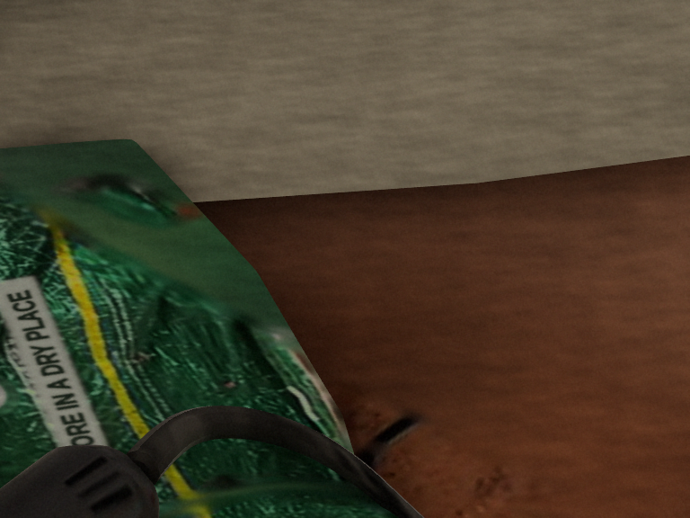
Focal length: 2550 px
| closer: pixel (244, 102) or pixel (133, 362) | pixel (133, 362) |
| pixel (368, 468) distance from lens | 110.8 cm |
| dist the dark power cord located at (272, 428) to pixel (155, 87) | 36.4 cm |
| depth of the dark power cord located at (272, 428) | 111.4 cm |
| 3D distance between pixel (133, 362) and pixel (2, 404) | 7.3 cm |
